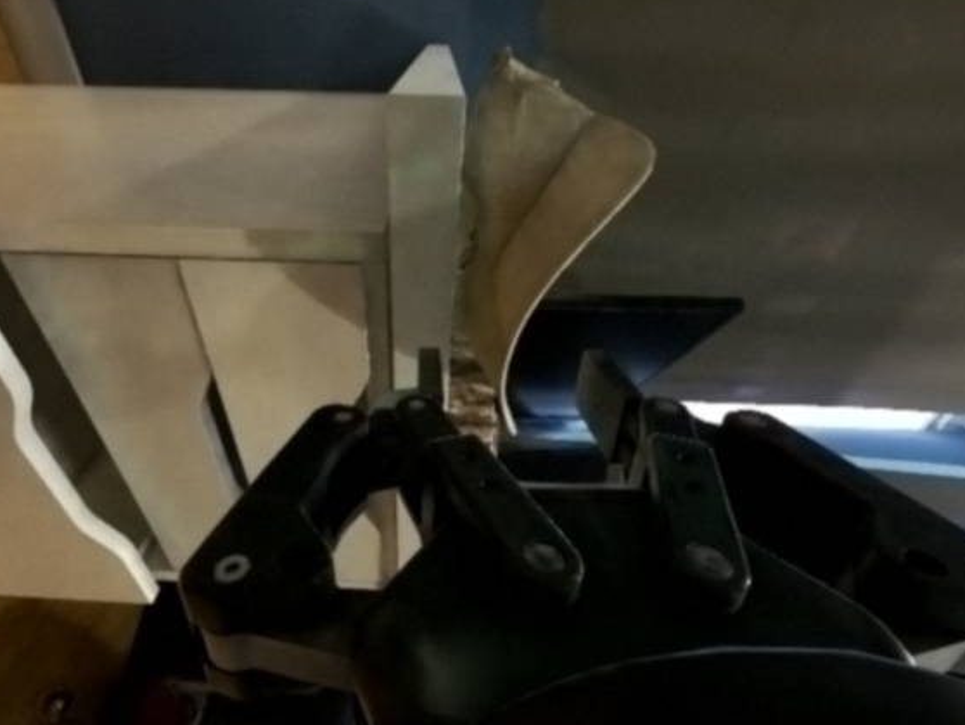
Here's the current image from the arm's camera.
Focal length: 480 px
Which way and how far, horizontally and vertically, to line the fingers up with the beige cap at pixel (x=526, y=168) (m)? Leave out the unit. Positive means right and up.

0.020, 0.059

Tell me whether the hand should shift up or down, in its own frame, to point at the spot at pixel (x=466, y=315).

down

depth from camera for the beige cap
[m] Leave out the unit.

0.225

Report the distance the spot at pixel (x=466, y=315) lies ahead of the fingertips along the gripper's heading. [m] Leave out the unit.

0.112

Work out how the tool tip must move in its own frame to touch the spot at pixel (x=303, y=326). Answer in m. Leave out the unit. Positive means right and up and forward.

-0.100, -0.029, 0.120

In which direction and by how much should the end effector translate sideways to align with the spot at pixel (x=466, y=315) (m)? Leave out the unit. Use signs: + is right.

-0.003

